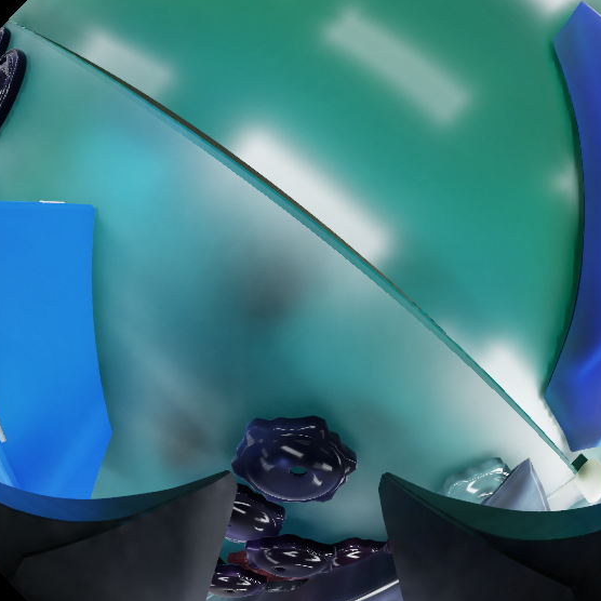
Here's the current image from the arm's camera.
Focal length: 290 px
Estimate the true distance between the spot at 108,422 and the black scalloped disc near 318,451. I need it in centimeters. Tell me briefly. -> About 10 cm, straight-line.
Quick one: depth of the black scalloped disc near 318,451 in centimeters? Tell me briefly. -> About 9 cm from the camera.
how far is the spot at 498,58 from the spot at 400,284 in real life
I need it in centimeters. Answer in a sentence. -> It comes to 13 cm.
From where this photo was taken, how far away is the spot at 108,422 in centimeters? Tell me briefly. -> Estimated at 11 cm.
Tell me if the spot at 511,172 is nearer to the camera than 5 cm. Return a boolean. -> false
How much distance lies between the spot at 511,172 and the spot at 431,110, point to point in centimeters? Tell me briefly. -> Roughly 5 cm.
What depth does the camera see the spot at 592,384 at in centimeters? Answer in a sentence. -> The spot at 592,384 sits about 10 cm away.
